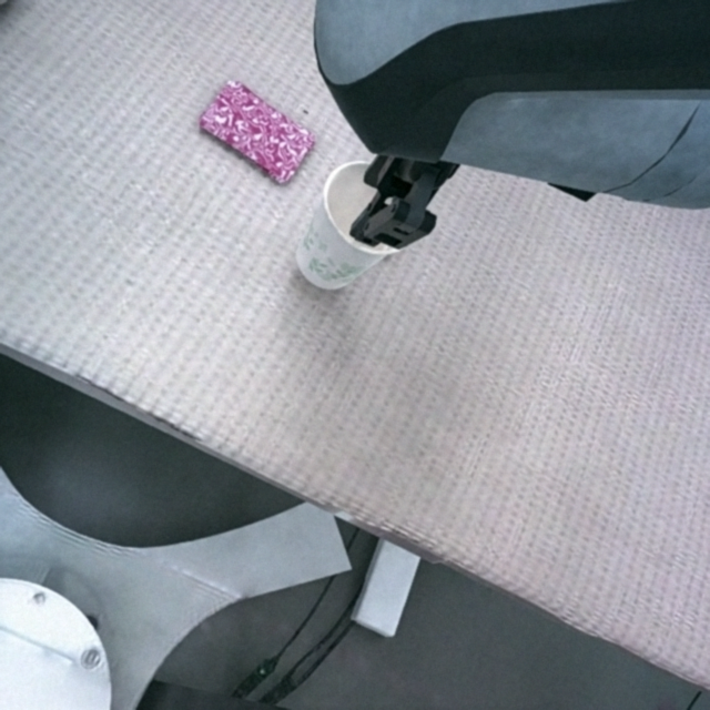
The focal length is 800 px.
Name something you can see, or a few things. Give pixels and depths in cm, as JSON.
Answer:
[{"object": "magenta cards", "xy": [267, 148], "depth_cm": 67.9}]

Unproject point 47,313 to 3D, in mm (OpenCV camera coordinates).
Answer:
(-220, -30, 574)

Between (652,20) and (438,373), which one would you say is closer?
(652,20)

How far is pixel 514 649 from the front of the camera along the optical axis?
1.356 metres

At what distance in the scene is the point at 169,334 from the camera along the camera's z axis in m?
0.603

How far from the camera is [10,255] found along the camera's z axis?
22.73 inches

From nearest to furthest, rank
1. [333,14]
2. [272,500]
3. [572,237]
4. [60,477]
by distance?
[333,14], [572,237], [60,477], [272,500]

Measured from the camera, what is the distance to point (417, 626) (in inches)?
51.41

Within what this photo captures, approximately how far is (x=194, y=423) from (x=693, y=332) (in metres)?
0.514

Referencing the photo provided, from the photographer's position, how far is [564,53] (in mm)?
176

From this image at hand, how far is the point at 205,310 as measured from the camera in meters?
0.620

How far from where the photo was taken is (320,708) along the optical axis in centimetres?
120.7

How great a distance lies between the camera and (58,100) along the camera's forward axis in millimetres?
631

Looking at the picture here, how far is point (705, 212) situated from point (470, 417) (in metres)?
0.403

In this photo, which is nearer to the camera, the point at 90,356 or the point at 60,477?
the point at 90,356

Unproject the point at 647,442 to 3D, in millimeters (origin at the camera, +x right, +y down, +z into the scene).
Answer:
(270, 80, 741)

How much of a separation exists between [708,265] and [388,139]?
2.284 feet

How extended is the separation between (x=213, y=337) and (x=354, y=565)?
77.7 centimetres
